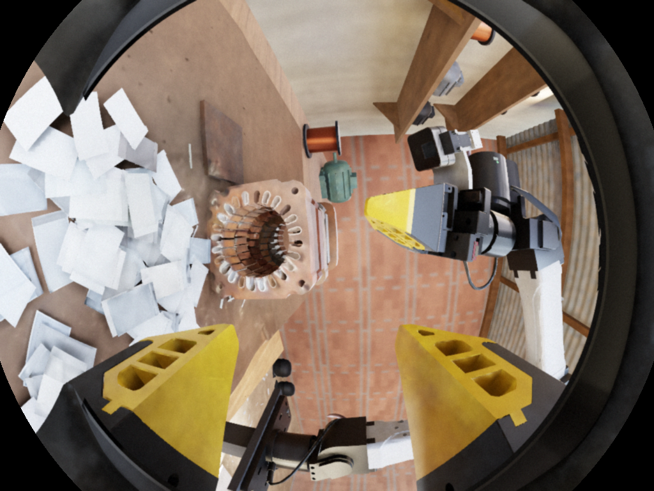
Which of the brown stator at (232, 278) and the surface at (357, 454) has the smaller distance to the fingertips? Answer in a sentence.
It's the brown stator at (232, 278) that's closer.
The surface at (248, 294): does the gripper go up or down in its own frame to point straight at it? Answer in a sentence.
In the end effector's frame, the vertical direction toward the surface at (248, 294) is down.
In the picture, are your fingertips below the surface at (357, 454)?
No.
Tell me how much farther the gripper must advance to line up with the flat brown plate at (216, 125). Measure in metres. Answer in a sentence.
It's 0.202 metres.
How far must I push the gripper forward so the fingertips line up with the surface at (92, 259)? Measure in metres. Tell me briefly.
Something like 0.014 metres.
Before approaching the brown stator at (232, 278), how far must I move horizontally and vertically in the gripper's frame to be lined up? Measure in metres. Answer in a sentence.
Aligning the claw with the brown stator at (232, 278) in the gripper's frame takes 0.091 metres left and 0.056 metres down.
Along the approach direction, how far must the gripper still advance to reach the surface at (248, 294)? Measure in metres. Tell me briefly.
Looks like 0.122 metres.
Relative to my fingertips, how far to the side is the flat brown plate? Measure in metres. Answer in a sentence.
It comes to 0.118 metres left.
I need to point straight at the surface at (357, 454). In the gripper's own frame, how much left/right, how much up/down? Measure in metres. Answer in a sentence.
To center the surface at (357, 454) on the tool axis, the gripper moves 0.044 metres right and 0.258 metres down.
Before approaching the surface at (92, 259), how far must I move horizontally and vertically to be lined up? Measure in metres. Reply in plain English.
Needs 0.132 metres left and 0.027 metres up to point at the surface at (92, 259).
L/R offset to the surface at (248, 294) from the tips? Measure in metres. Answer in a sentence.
My estimate is 0.071 metres left.
